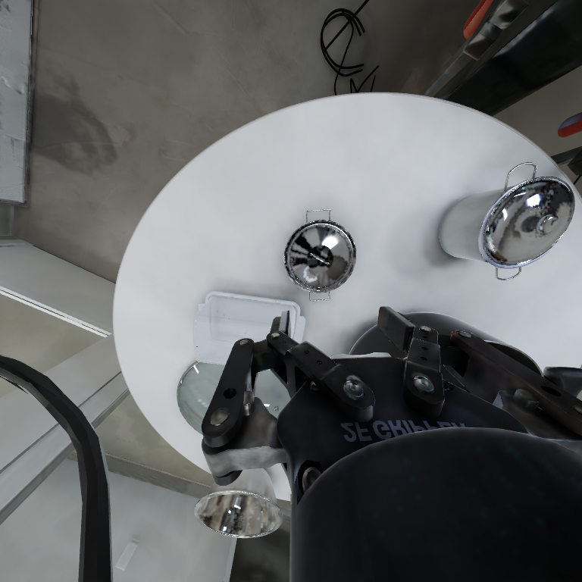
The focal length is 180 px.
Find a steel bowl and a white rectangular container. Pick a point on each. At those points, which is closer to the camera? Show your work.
Steel bowl: at (234, 510), depth ≈ 46.0 cm
White rectangular container: at (300, 322), depth ≈ 29.9 cm
Comparison: 29.9 < 46.0
Answer: white rectangular container
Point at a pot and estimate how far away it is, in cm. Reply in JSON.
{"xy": [460, 243], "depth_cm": 23.7}
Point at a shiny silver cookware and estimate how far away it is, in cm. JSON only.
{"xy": [517, 220], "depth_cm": 19.2}
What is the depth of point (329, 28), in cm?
70.4
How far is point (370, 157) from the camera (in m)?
0.240
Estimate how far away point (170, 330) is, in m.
0.334
